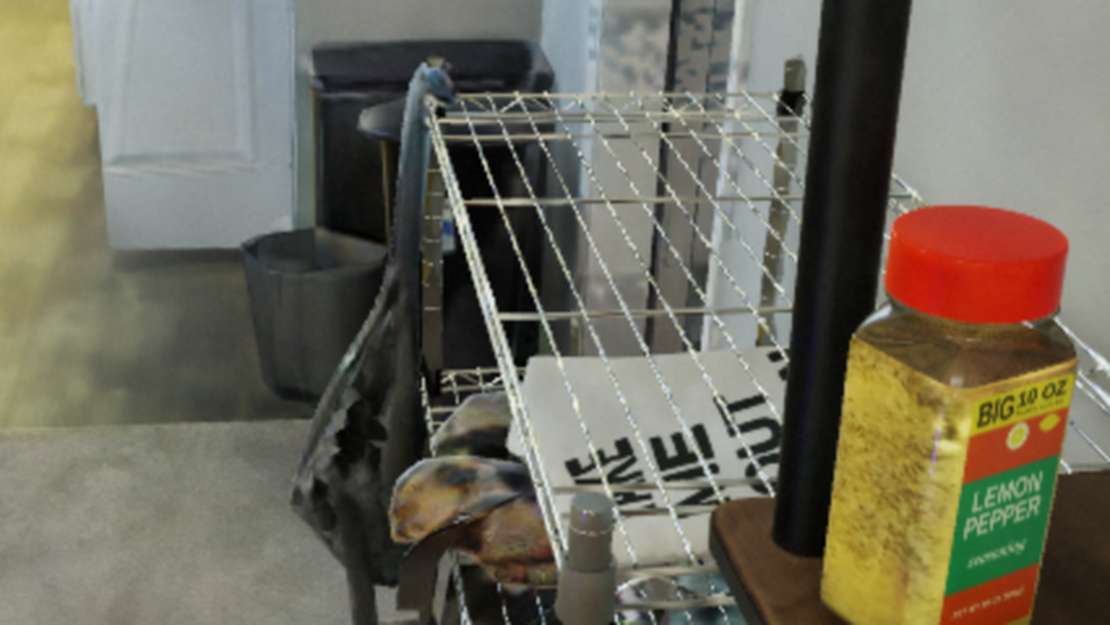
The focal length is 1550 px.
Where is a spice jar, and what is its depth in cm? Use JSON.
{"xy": [949, 402], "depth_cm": 47.6}
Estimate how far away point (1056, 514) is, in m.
0.620
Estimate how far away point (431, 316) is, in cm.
164.5
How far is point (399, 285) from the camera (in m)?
1.610
